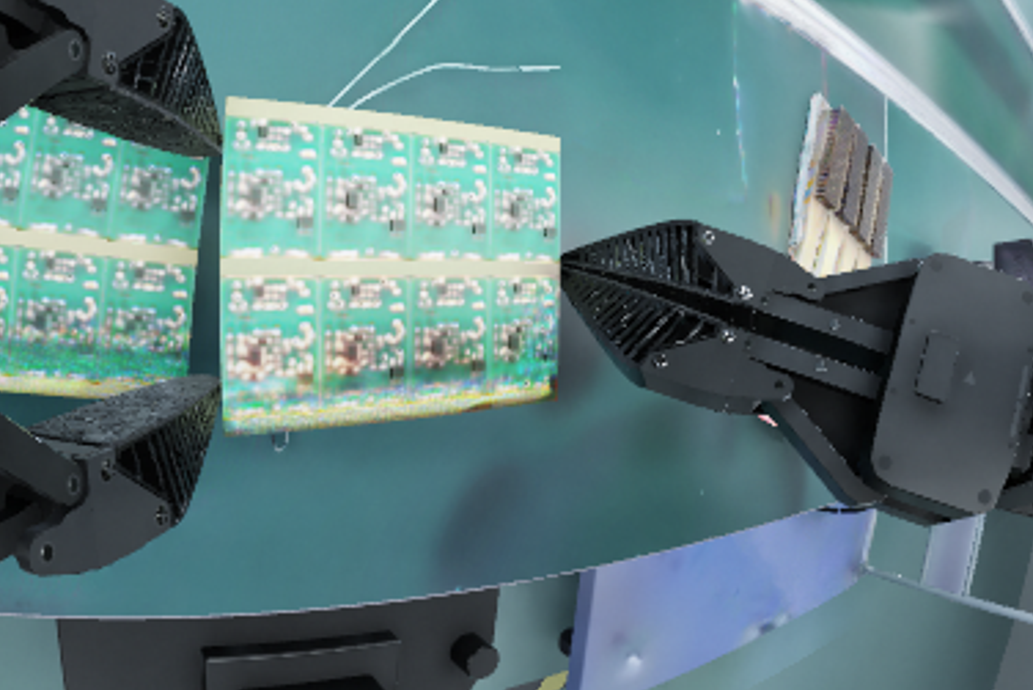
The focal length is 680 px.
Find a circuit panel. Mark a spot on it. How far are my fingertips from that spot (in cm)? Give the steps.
Where the fingertips would meet: pixel (214, 266), depth ≈ 19.3 cm
Circuit panel: pixel (328, 235), depth ≈ 19.9 cm
Forward = object depth − fingertip depth = 19.9 − 19.3 = 0.6 cm
Right of the fingertips ≈ 3.5 cm
Down from the fingertips ≈ -0.9 cm
Straight-line distance = √(forward² + right² + down²) = √(0.6² + 3.5² + (-0.9)²) = 3.7 cm
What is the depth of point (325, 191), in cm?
19.9
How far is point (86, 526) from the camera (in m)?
0.11
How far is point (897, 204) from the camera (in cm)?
59.1
